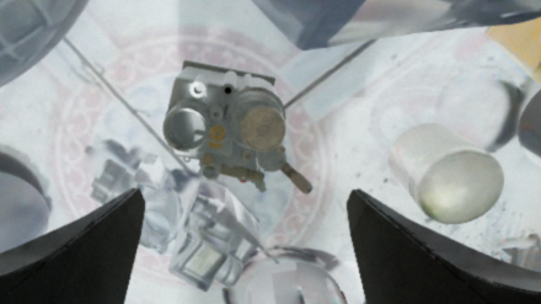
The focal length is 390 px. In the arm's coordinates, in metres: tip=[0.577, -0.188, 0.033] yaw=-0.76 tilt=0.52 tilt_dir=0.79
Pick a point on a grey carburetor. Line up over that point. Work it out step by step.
Grey carburetor: at (240, 113)
Where the gripper would land: (245, 125)
Gap right in the picture ≈ -0.003 m
Gap up in the picture ≈ 0.006 m
Picture right, in the arm's axes = (cos(yaw), sin(yaw)) = (cos(-0.76), sin(-0.76)) = (0.725, -0.689)
Picture up, in the arm's axes = (-sin(yaw), cos(yaw)) = (0.689, 0.725)
Move = gap right × picture right + gap up × picture up = -0.003 × (0.725, -0.689) + 0.006 × (0.689, 0.725) = (0.002, 0.006) m
Target = tip + move = (0.577, -0.188) + (0.002, 0.006) = (0.579, -0.182) m
Distance to move = √(0.002² + 0.006²) = 0.006 m
Lined up before the move (within 0.02 m)? 0.006 < 0.02, so yes
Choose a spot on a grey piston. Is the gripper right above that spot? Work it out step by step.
Grey piston: at (444, 193)
Where the gripper would land: (245, 125)
Gap right in the picture ≈ 0.136 m
Gap up in the picture ≈ -0.057 m
Picture right, in the arm's axes = (cos(yaw), sin(yaw)) = (cos(-0.76), sin(-0.76)) = (0.725, -0.689)
Picture up, in the arm's axes = (-sin(yaw), cos(yaw)) = (0.689, 0.725)
Move = gap right × picture right + gap up × picture up = 0.136 × (0.725, -0.689) + (-0.057) × (0.689, 0.725) = (0.059, -0.135) m
Target = tip + move = (0.577, -0.188) + (0.059, -0.135) = (0.636, -0.323) m
Distance to move = √(0.059² + (-0.135)²) = 0.147 m
Lined up (within 0.02 m)? 0.147 ≥ 0.02, so no
